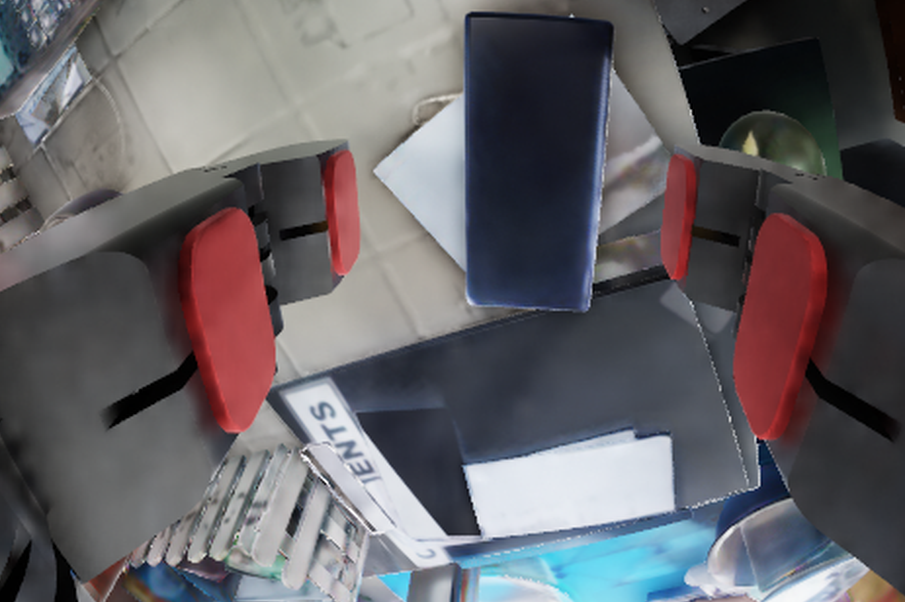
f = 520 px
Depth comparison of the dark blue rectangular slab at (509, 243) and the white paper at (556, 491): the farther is the white paper.
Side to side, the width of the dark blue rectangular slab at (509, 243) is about 6.8 cm.
